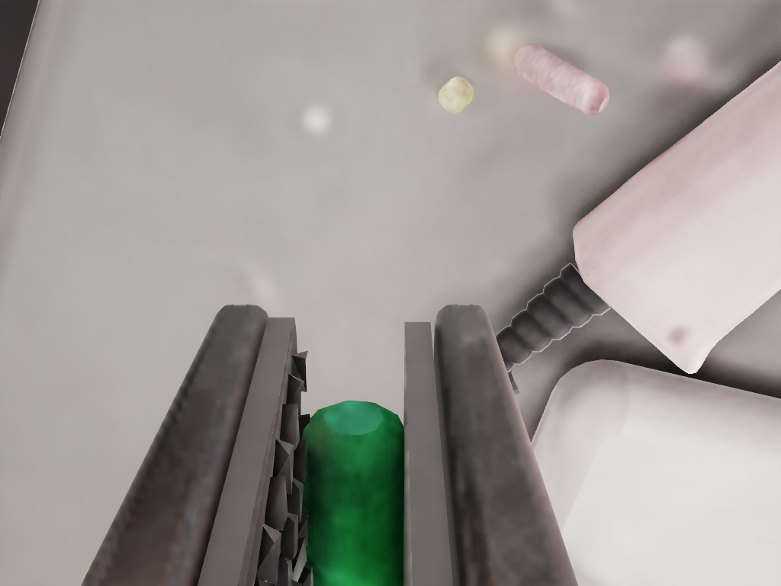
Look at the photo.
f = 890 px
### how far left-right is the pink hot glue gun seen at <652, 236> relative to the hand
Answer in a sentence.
To be in line with the pink hot glue gun seen at <652, 236>, the fingertips should slide 1.7in right.

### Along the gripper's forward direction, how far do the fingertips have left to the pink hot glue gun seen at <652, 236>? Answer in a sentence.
Ignoring sideways offset, the pink hot glue gun seen at <652, 236> is ahead of the fingertips along the gripper's axis by 2.6in.

